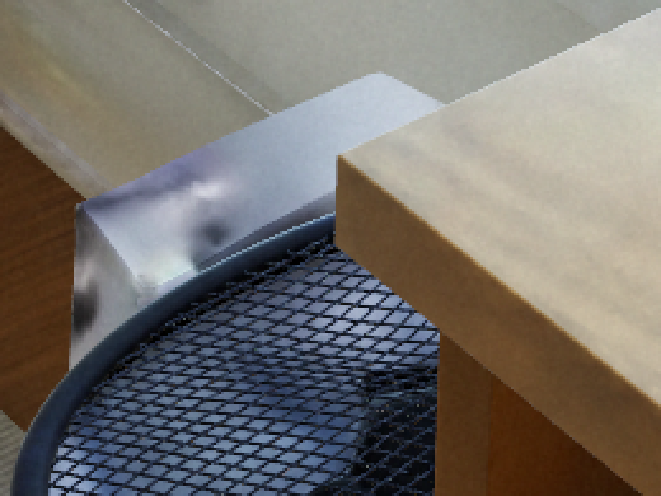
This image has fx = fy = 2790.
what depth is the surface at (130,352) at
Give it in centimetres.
105.4 cm.
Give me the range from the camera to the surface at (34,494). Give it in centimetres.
95.9 cm.
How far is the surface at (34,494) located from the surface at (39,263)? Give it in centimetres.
77.0 cm.
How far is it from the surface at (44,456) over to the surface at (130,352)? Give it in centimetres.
8.3 cm.
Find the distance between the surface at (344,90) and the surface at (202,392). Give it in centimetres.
18.3 cm.
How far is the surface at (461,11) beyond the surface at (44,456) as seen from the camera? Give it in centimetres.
39.5 cm.
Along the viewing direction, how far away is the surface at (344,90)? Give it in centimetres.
119.8 cm.
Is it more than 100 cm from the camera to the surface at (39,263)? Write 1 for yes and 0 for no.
1
